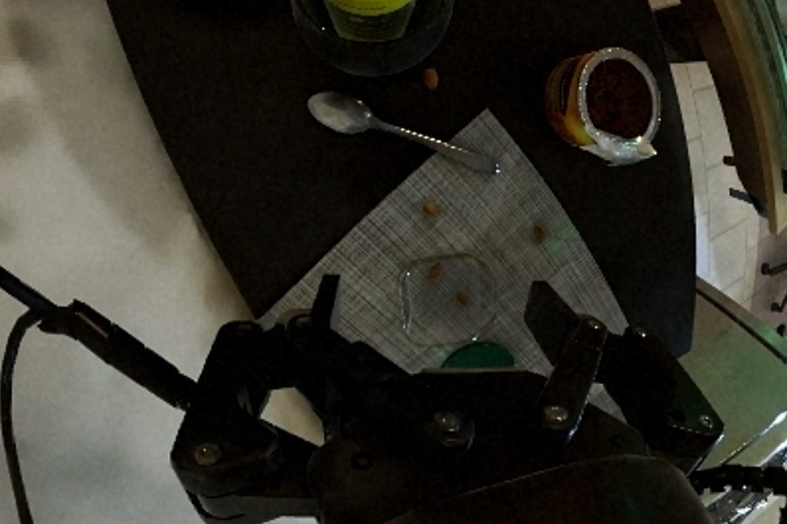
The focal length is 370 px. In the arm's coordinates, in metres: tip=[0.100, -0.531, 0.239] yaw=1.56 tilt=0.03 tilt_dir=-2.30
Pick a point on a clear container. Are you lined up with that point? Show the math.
Clear container: pixel (465, 275)
Where the gripper would land: (408, 206)
Offset right in the image ≈ 0.059 m
Offset up in the image ≈ -0.060 m
Image right, in the arm's axes = (cos(yaw), sin(yaw)) = (cos(1.56), sin(1.56)) = (0.011, 1.000)
Image up, in the arm's axes = (-sin(yaw), cos(yaw)) = (-1.000, 0.011)
Move = offset right × image right + offset up × image up = 0.059 × (0.011, 1.000) + (-0.060) × (-1.000, 0.011) = (0.061, 0.058) m
New position = tip + move = (0.100, -0.531) + (0.061, 0.058) = (0.161, -0.473) m
Distance to move = √(0.061² + 0.058²) = 0.084 m
Lined up (within 0.02 m)? 0.084 ≥ 0.02, so no
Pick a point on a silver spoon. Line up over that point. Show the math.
Silver spoon: pixel (333, 109)
Where the gripper would land: (408, 206)
Offset right in the image ≈ -0.066 m
Offset up in the image ≈ 0.080 m
Image right, in the arm's axes = (cos(yaw), sin(yaw)) = (cos(1.56), sin(1.56)) = (0.011, 1.000)
Image up, in the arm's axes = (-sin(yaw), cos(yaw)) = (-1.000, 0.011)
Move = offset right × image right + offset up × image up = -0.066 × (0.011, 1.000) + 0.080 × (-1.000, 0.011) = (-0.081, -0.065) m
New position = tip + move = (0.100, -0.531) + (-0.081, -0.065) = (0.019, -0.596) m
Distance to move = √((-0.081)² + (-0.065)²) = 0.104 m
Lined up before the move (within 0.02 m)? 0.104 ≥ 0.02, so no
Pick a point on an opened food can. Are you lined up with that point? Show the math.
Opened food can: pixel (647, 97)
Where the gripper would land: (408, 206)
Offset right in the image ≈ 0.195 m
Offset up in the image ≈ 0.124 m
Image right, in the arm's axes = (cos(yaw), sin(yaw)) = (cos(1.56), sin(1.56)) = (0.011, 1.000)
Image up, in the arm's axes = (-sin(yaw), cos(yaw)) = (-1.000, 0.011)
Move = offset right × image right + offset up × image up = 0.195 × (0.011, 1.000) + 0.124 × (-1.000, 0.011) = (-0.122, 0.196) m
New position = tip + move = (0.100, -0.531) + (-0.122, 0.196) = (-0.022, -0.335) m
Distance to move = √((-0.122)² + 0.196²) = 0.231 m
Lined up (within 0.02 m)? 0.231 ≥ 0.02, so no
